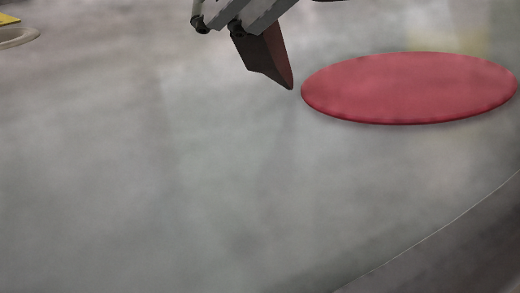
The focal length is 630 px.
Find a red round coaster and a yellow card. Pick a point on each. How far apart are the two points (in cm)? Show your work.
Red round coaster: at (421, 79), depth ≈ 27.8 cm
Yellow card: at (10, 19), depth ≈ 52.0 cm
Offset across the image ≈ 28.9 cm
Depth offset = 52.0 - 27.8 = 24.2 cm
Straight-line distance = √(offset across the image² + depth offset²) = √(28.9² + 24.2²) = 37.7 cm
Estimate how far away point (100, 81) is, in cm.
33.7
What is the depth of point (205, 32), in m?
0.225
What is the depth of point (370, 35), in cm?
36.5
